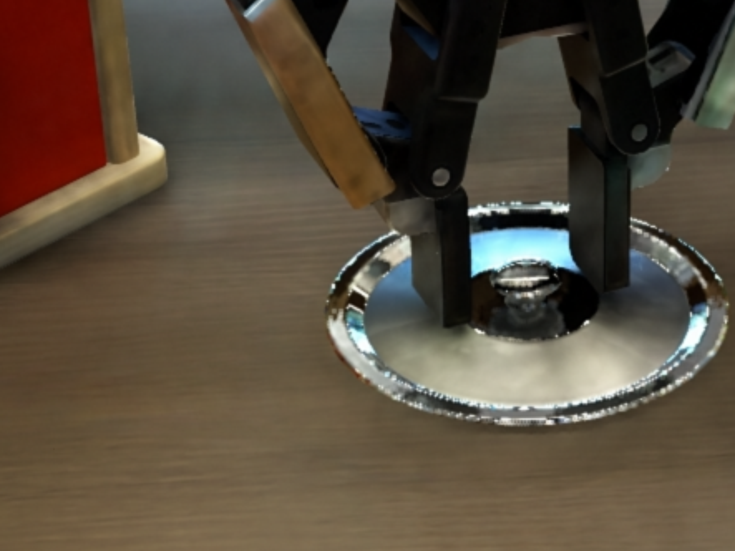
Q1. What distance separates the surface at [183, 10] from the camera?
A1. 78.4 cm.

Q2. Please report the distance between the lens and the surface at [700, 452].
A2. 58.2 cm.

Q3. Measure the straight-line distance from the surface at [700, 452] to the surface at [183, 10].
A3. 26.9 cm.

Q4. How far would I have to move to get from the surface at [682, 424] to the surface at [337, 112] in a straight line?
A4. 10.8 cm.

Q5. Let me know the depth of the surface at [682, 424].
A5. 59.2 cm.

Q6. Need the farther of the surface at [92, 195] and the surface at [211, 498] from the camera.
A6. The surface at [92, 195].

